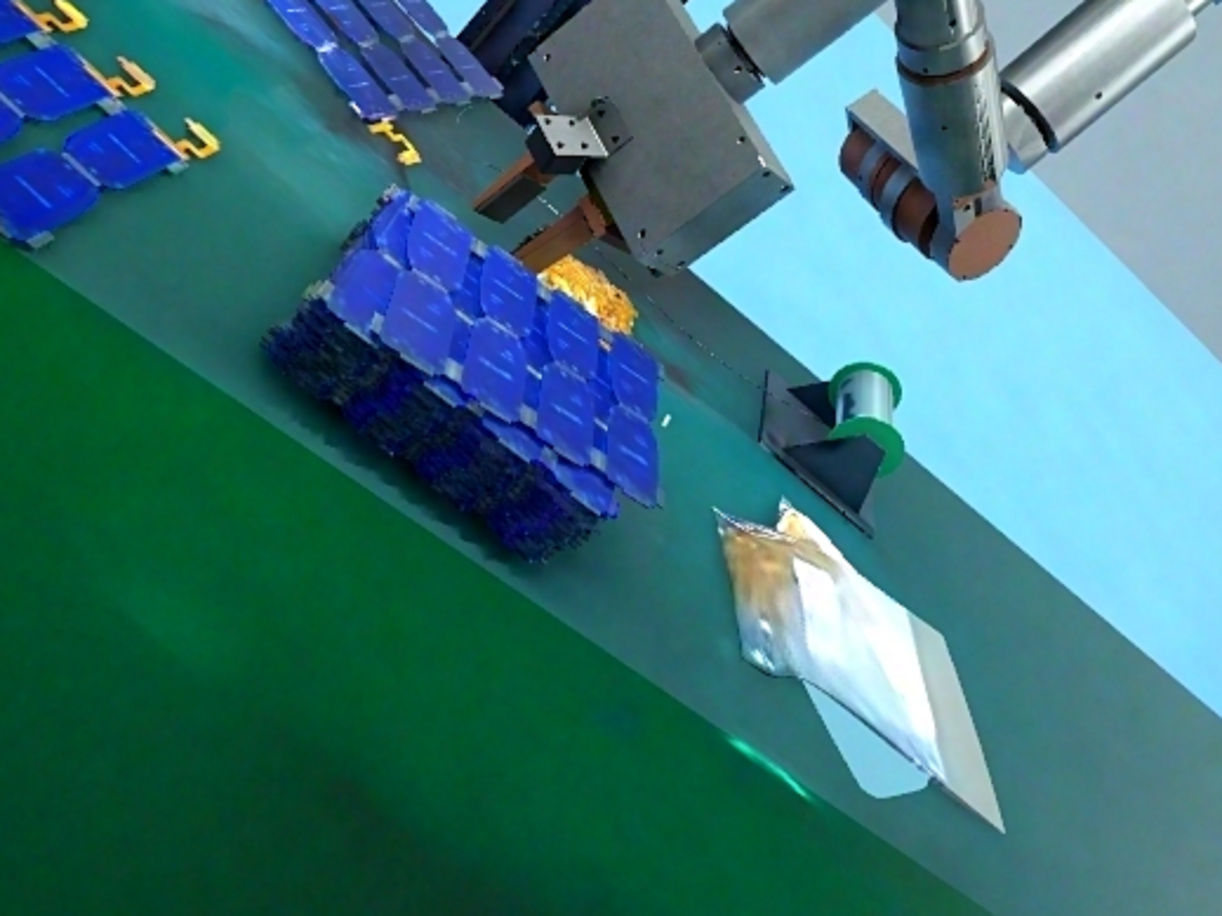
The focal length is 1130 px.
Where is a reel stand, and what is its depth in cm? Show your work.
Position in the image: (865, 394)
Opposite edges: (765, 449), (904, 449)
Apparent size = 904 − 765 = 139 px
Actual size ≈ 9.4 cm
Depth = focal length × actual size ÷ apparent size = 1130 × 9.4 ÷ 139 = 76.4 cm
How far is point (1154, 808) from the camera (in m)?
0.863
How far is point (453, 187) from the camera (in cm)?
70.2
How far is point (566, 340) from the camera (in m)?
0.583
